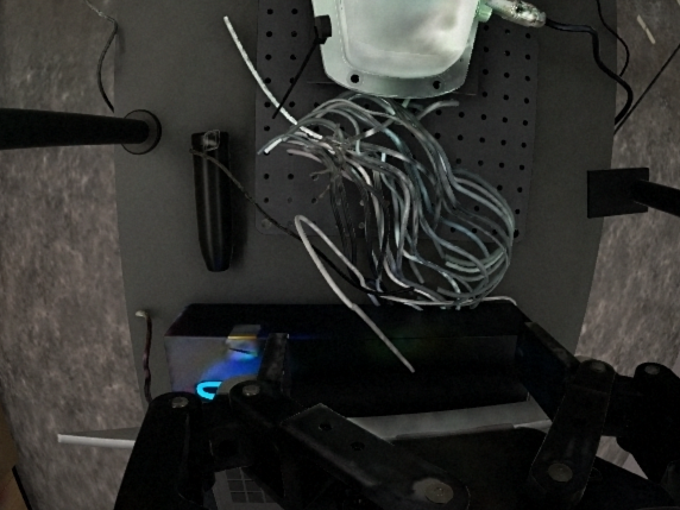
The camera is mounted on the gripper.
distance from the black cylinder at (205, 175) to the surface at (518, 453) (cm)?
40.4
If I drew a straight line from the surface at (649, 202) to the surface at (35, 321), how long would it be (cm)?
191.3
Compare the depth of the black cylinder at (205, 175) and the surface at (518, 453); which is closer to the camera?
surface at (518, 453)
Out of the surface at (35, 321) and the surface at (161, 386), which one is the farther away?
surface at (35, 321)
Going by depth from the camera, is the surface at (649, 202) the nearer one relative to the surface at (634, 333)?
yes
